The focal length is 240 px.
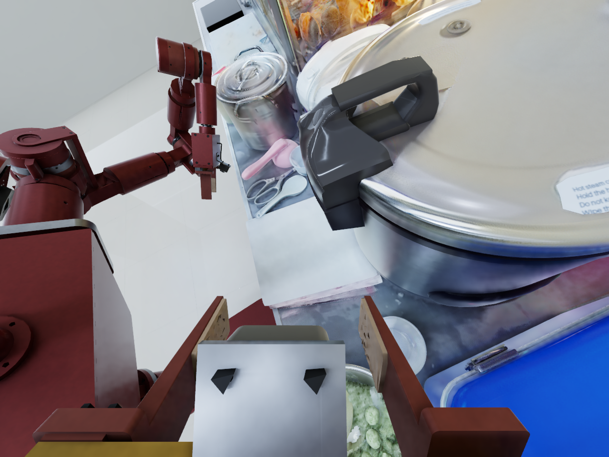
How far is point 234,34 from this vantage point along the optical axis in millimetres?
1166

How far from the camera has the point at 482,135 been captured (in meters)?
0.228

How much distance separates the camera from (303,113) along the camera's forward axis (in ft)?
2.708

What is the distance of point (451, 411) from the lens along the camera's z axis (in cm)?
6.7

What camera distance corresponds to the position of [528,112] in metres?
0.224

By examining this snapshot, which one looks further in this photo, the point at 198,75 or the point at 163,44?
the point at 198,75

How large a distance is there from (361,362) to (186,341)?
0.461 m

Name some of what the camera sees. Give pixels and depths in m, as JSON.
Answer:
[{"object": "steel pot", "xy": [273, 123], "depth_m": 0.698}, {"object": "pink utensil", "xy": [278, 156], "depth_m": 0.714}, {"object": "pot lid", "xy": [249, 82], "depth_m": 0.640}]

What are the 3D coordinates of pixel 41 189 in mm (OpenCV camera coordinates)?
(-444, -66, 398)

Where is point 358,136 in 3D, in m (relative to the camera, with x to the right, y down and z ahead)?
(0.054, -0.091, 0.235)

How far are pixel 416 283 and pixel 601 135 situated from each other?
26.9 cm

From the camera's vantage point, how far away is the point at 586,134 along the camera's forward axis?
0.656 feet

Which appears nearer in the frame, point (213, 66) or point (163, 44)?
point (163, 44)

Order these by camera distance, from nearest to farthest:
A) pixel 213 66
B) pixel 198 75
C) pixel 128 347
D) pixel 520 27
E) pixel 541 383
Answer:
pixel 541 383, pixel 520 27, pixel 128 347, pixel 198 75, pixel 213 66

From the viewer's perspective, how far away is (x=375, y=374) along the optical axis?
0.344 ft

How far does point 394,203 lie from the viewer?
23.0cm

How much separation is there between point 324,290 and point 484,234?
0.385m

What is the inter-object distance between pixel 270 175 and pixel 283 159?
0.065 metres
